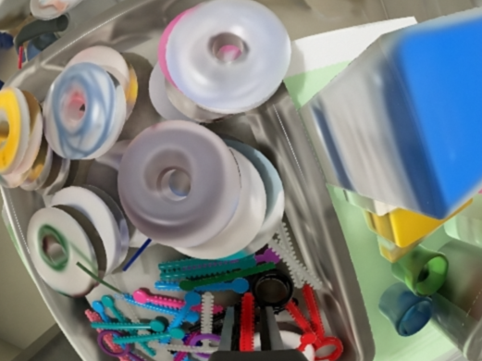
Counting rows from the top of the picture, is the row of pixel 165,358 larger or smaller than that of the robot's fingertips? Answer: The row number is larger for pixel 165,358.
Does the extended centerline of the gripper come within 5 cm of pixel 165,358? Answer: No
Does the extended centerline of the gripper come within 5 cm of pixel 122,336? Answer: No
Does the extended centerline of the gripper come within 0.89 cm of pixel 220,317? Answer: No
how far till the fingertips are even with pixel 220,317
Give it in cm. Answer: Close to 1.1 cm.
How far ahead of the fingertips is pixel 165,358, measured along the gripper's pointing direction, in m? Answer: Looks like 0.021 m.
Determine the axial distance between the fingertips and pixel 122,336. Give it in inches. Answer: Around 0.6 in forward.
